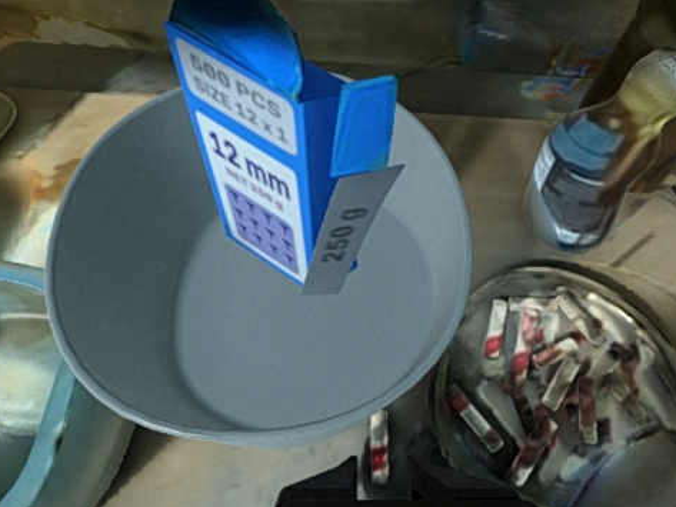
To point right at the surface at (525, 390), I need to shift 7 centimeters right and 3 centimeters up.
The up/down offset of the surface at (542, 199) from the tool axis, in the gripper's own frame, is 12 centimeters up.
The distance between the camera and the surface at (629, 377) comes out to 22 centimeters.
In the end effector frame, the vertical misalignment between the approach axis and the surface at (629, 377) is 3 centimeters up.
